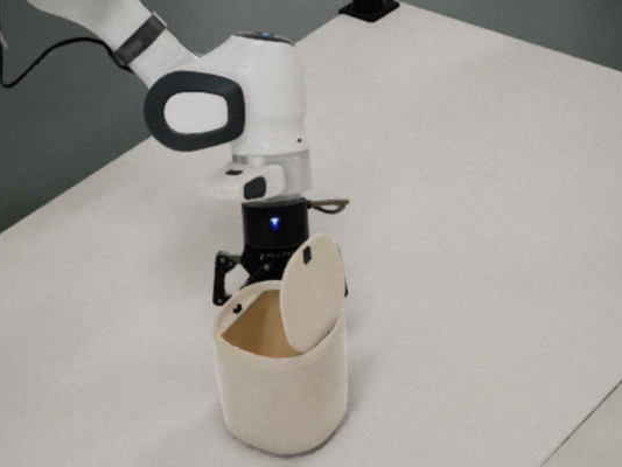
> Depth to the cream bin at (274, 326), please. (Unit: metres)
1.8 m
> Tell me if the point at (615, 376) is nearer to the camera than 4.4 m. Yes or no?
Yes
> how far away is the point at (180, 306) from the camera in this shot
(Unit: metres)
2.0 m
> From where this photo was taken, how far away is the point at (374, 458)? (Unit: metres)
1.7 m
